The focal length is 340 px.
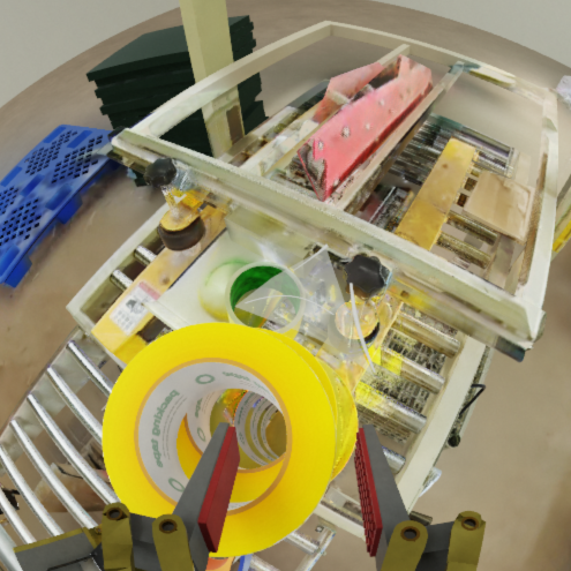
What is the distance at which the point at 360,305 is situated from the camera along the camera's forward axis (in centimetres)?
35.7

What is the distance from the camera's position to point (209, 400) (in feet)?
0.833

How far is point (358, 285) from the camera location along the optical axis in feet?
0.999

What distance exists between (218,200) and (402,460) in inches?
17.60

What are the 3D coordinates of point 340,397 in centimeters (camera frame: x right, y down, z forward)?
(4.4, 9.0, 26.4)

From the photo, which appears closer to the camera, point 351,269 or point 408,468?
point 351,269

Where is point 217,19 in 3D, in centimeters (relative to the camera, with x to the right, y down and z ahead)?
(-15.3, -54.8, 55.4)

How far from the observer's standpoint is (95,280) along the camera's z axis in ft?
2.084

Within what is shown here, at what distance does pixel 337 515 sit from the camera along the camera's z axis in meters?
0.401

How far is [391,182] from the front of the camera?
903 mm

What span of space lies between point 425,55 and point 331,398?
92.3 centimetres

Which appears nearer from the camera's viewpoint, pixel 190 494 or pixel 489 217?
pixel 190 494

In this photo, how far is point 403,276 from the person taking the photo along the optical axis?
1.137 feet

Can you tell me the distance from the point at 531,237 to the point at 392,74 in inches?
11.57

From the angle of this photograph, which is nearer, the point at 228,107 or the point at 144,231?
the point at 144,231

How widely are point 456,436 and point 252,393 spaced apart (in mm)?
749

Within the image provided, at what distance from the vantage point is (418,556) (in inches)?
2.77
